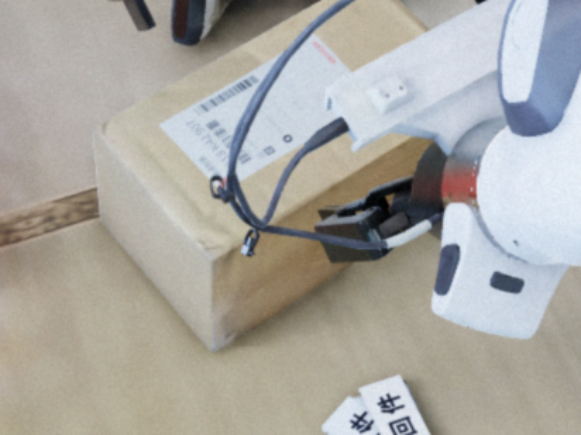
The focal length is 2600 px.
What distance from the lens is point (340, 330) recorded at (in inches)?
70.47

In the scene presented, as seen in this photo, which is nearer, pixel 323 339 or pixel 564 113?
pixel 564 113

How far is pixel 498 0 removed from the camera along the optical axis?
156.4 cm

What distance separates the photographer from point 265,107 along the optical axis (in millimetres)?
1778

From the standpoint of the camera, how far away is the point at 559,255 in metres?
1.458

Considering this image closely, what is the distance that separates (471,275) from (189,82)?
0.354 meters

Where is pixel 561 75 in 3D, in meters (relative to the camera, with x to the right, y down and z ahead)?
(0.148, -0.078, 1.426)

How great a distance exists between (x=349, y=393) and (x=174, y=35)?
0.330 metres

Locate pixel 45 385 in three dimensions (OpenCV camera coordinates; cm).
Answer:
(-16.6, 11.4, 176.8)

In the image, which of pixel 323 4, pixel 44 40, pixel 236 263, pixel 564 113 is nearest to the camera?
pixel 564 113

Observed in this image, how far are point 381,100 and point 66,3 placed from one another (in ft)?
1.703

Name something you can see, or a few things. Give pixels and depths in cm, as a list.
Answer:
- white return label (385, 411): 173.7 cm

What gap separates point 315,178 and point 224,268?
3.44 inches

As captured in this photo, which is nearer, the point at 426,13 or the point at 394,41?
the point at 394,41

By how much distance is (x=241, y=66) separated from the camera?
5.922 feet

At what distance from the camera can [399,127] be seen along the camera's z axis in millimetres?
1535

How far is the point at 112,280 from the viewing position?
1820mm

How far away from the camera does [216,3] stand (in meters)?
1.928
